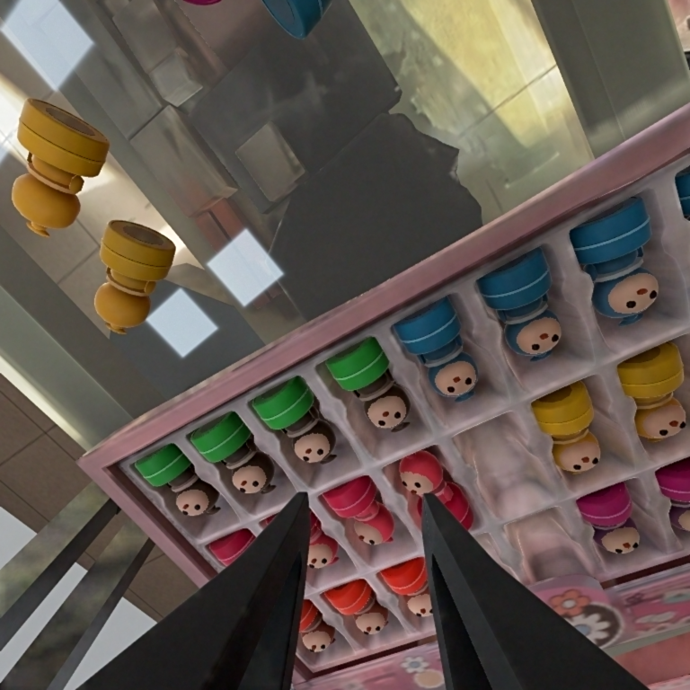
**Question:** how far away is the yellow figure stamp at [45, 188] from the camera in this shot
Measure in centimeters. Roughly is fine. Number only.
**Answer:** 11

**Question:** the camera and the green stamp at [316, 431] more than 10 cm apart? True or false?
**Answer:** True

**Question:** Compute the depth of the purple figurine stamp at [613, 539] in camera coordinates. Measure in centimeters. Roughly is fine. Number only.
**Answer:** 15

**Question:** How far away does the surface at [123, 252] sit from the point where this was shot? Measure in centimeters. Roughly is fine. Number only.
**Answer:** 11

